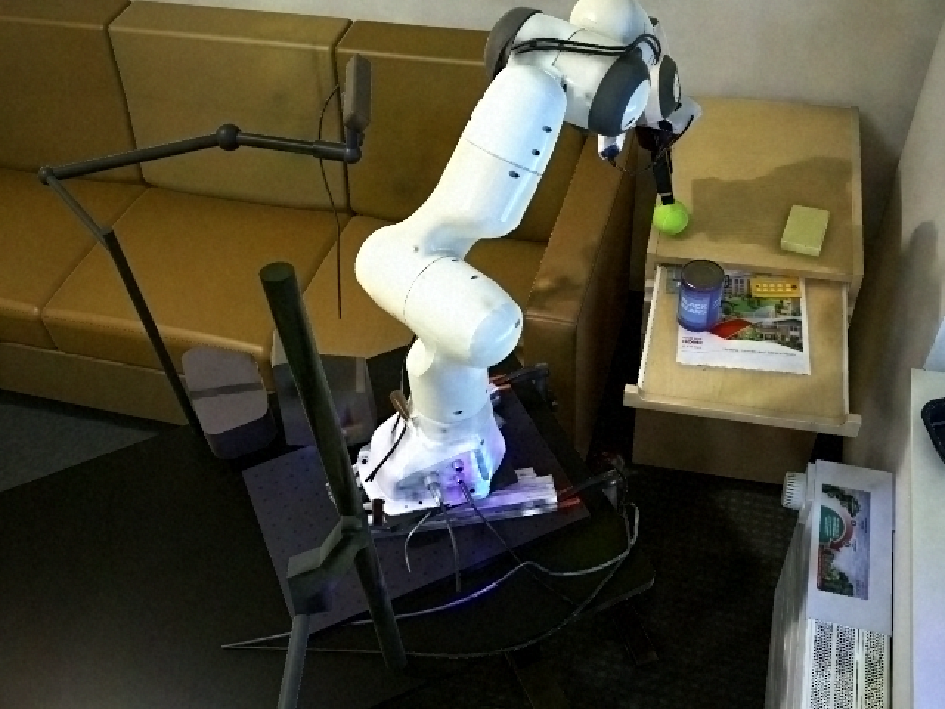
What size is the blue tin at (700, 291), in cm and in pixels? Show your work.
True size ≈ 13.0 cm
Endpoints: (696, 332), (704, 260)
Apparent size = √((704 - 696)² + (332 - 260)²) = 72 px
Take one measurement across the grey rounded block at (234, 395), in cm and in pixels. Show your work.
True size ≈ 11.3 cm
Endpoints: (195, 409), (264, 386)
Apparent size = √((264 - 195)² + (409 - 386)²) = 73 px
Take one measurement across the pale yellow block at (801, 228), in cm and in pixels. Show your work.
True size ≈ 7.3 cm
Endpoints: (785, 225), (824, 234)
Apparent size = √((824 - 785)² + (234 - 225)²) = 40 px
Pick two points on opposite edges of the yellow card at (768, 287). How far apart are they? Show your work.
True size ≈ 9.0 cm
Endpoints: (750, 287), (799, 287)
Apparent size = 799 - 750 = 49 px
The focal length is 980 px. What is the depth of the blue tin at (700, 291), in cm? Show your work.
Depth = focal length × true size / apparent size = 980 × 13.0 / 72 = 176.9 cm
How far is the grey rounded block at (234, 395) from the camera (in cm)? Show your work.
Depth = focal length × true size / apparent size = 980 × 11.3 / 73 = 151.7 cm
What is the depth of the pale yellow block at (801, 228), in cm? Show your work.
Depth = focal length × true size / apparent size = 980 × 7.3 / 40 = 178.8 cm
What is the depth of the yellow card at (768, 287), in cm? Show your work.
Depth = focal length × true size / apparent size = 980 × 9.0 / 49 = 180.0 cm
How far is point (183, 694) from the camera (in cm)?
133.8
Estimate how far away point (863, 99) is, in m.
2.117
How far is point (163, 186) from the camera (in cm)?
260.8
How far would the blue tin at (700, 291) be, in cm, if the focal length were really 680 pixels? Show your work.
Depth = focal length × true size / apparent size = 680 × 13.0 / 72 = 122.8 cm
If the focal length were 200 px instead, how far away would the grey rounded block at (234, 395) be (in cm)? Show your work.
Depth = focal length × true size / apparent size = 200 × 11.3 / 73 = 31.0 cm
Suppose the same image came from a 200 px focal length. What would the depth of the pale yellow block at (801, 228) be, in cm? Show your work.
Depth = focal length × true size / apparent size = 200 × 7.3 / 40 = 36.5 cm
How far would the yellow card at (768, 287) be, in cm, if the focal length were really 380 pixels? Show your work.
Depth = focal length × true size / apparent size = 380 × 9.0 / 49 = 69.8 cm
